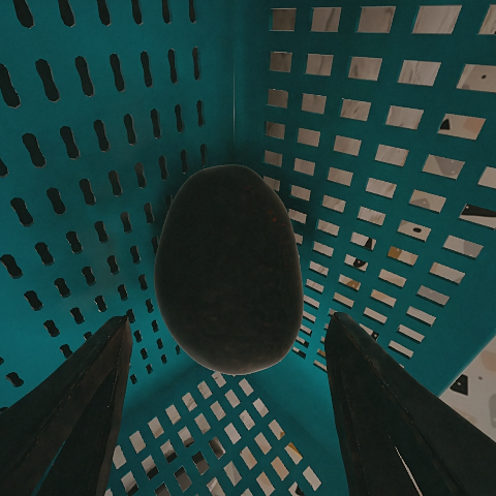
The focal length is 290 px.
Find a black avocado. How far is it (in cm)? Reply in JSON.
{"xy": [204, 298], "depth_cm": 10.0}
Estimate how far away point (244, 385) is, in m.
0.270
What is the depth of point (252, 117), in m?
0.109
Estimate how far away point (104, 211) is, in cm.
9.8
